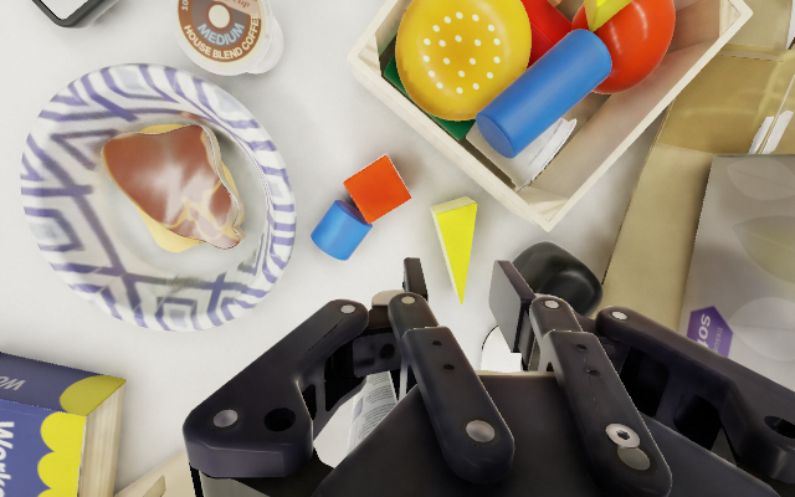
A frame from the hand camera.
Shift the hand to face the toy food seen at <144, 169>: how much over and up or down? Left by 7 in, up by 1 in.
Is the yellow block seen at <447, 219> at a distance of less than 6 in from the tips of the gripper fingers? Yes.
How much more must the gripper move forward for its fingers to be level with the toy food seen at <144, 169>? 3 in.
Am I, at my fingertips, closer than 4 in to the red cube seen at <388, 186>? Yes.
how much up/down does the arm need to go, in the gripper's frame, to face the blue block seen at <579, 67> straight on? Up by 3 in.
